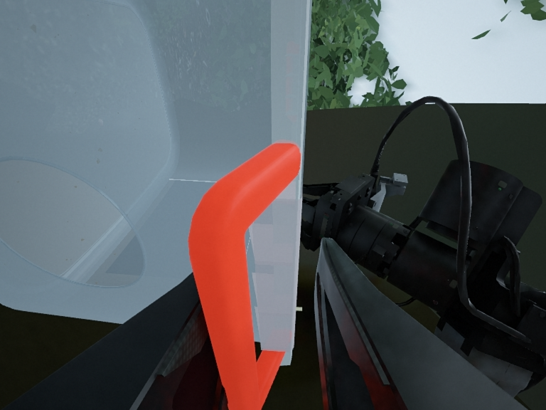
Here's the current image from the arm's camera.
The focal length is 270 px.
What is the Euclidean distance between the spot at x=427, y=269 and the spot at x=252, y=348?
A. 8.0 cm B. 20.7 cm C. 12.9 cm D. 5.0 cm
B.
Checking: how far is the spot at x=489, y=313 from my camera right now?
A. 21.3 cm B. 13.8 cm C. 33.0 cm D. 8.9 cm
A.
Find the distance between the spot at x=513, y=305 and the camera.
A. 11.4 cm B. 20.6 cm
B.
